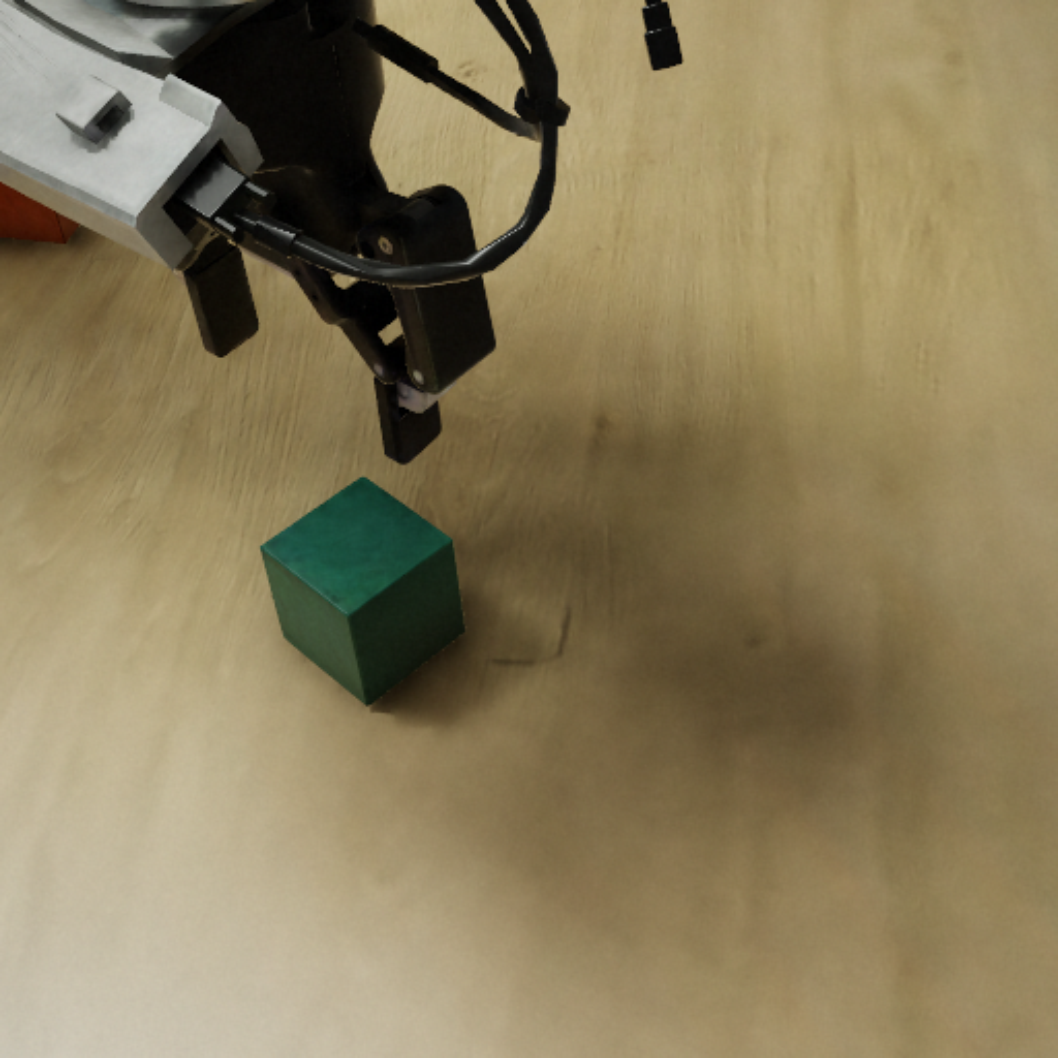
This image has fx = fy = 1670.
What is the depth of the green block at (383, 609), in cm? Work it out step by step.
True span ≈ 7.0 cm
Endpoints: (308, 512), (425, 663)
Apparent span = sqrt((425 - 308)^2 + (663 - 512)^2) = 191 px
Depth = focal length * true span / apparent span = 1670 * 7.0 / 191 = 61.2 cm
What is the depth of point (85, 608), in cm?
65.2
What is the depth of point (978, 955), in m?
0.524
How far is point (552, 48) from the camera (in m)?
0.934
